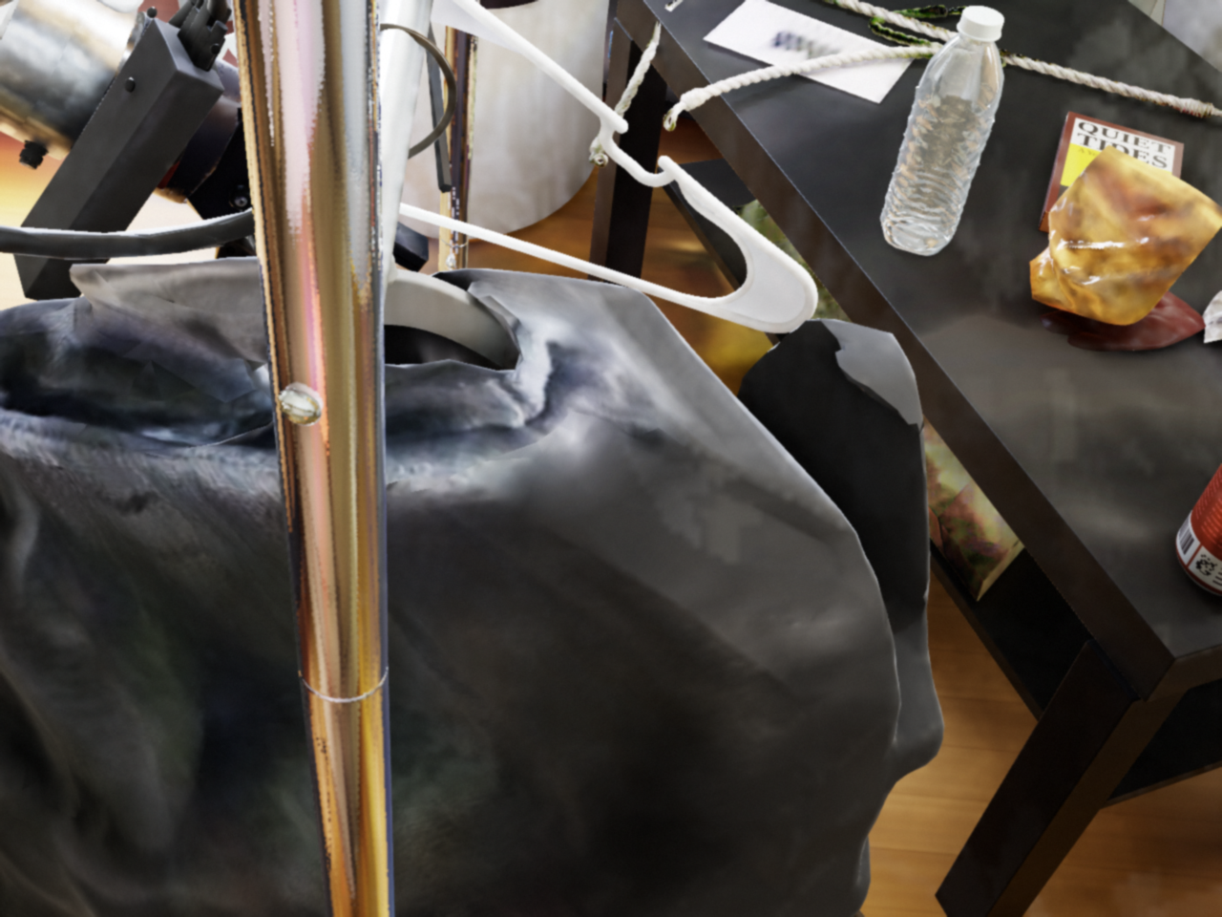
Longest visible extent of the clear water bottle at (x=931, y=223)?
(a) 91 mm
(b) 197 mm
b

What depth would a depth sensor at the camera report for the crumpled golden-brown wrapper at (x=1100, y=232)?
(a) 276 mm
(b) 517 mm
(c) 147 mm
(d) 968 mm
d

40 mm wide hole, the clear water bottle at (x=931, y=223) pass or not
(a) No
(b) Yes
a

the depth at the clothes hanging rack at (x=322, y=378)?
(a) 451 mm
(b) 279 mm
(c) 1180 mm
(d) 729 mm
b

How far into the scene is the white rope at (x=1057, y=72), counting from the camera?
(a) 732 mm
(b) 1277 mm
b

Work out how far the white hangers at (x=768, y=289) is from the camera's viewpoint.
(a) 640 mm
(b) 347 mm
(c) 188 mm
a

